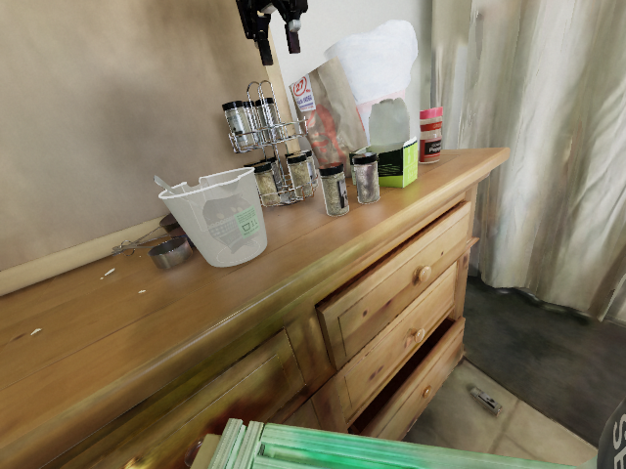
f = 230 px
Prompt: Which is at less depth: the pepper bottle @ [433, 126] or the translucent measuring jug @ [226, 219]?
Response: The translucent measuring jug

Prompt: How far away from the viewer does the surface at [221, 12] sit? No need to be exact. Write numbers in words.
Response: Fifty-one centimetres

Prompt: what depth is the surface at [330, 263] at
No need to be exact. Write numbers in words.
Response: Thirty-one centimetres

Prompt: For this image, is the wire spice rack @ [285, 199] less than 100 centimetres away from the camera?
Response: Yes

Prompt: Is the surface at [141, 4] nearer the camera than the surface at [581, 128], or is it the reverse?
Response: The surface at [141, 4]

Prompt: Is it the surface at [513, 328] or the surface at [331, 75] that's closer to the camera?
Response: The surface at [331, 75]

